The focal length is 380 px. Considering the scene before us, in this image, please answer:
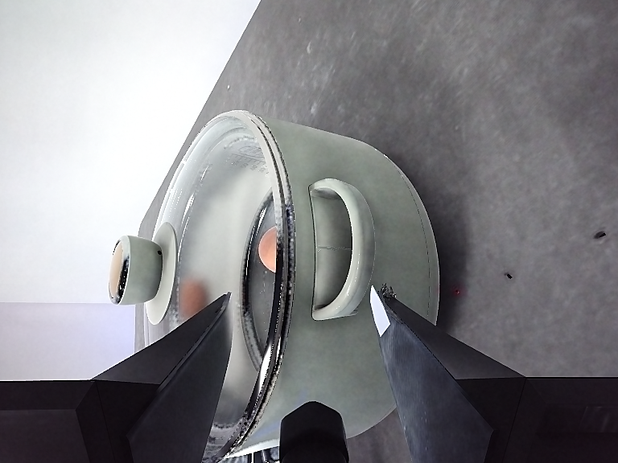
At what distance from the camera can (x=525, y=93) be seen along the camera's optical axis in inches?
9.33

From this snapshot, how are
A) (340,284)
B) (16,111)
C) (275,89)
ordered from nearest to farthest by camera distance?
(340,284)
(275,89)
(16,111)

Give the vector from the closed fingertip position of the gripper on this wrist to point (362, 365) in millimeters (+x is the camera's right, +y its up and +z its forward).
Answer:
(31, -48, 77)

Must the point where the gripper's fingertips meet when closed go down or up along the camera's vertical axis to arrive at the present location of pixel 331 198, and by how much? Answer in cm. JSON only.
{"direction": "up", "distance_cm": 4.4}

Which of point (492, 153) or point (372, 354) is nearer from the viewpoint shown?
point (372, 354)

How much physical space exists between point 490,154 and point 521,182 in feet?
0.095

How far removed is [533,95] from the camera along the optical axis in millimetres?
233

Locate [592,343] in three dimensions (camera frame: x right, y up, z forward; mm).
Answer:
(144, -57, 194)

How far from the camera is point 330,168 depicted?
0.733 feet

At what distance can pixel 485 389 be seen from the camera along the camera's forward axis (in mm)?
68

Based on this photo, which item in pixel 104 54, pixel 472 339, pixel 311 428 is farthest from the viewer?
pixel 104 54

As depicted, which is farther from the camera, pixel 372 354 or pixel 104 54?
pixel 104 54

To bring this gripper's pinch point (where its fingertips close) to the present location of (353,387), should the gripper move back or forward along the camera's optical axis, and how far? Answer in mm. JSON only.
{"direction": "forward", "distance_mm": 81}

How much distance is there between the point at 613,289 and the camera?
0.190m

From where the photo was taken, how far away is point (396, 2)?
34.1 cm

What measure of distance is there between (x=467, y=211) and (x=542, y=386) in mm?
219

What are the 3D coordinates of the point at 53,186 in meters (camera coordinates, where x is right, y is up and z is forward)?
(-0.596, 0.104, 0.894)

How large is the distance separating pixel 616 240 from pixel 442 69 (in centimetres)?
17.0

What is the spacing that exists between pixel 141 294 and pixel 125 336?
1562 millimetres

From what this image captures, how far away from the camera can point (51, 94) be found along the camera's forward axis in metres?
0.675

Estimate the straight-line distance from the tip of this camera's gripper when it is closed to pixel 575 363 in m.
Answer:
0.160

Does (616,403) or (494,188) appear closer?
(616,403)

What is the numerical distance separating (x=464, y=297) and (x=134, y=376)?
22.4cm

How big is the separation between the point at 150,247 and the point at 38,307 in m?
1.570

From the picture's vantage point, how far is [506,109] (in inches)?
9.68

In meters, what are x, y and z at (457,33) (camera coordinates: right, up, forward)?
(0.110, 0.147, 0.284)

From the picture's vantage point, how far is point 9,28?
0.564 meters
